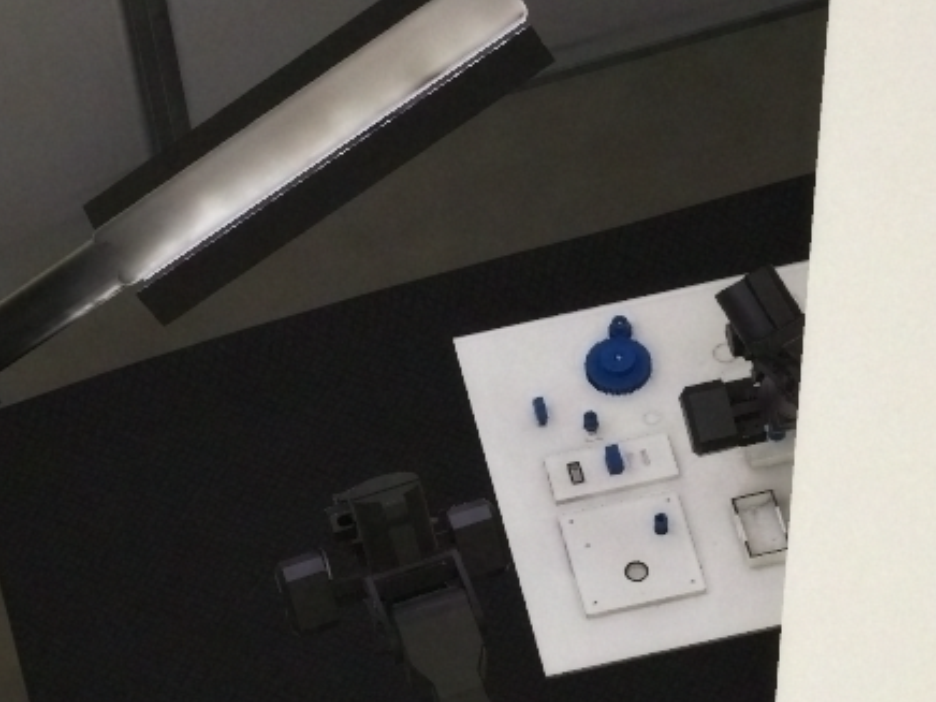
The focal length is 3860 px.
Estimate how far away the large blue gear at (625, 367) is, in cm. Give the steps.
True size: about 6.3 cm
Edges: (583, 367), (652, 367)
Size in the image = 652 - 583 = 69 px
Depth = focal length * true size / size in the image = 3860 * 6.3 / 69 = 352.4 cm
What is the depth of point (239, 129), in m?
2.930
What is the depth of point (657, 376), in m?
3.613
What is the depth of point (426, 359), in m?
3.666
